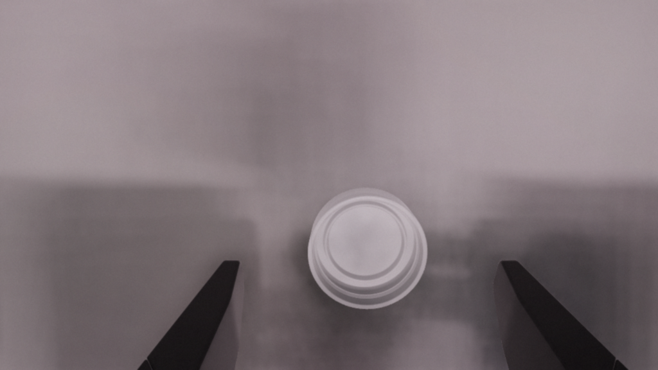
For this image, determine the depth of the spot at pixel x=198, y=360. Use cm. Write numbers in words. Ten centimetres
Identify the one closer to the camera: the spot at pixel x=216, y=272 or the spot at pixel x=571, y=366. The spot at pixel x=571, y=366
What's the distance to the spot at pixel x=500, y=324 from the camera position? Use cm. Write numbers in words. Thirteen centimetres
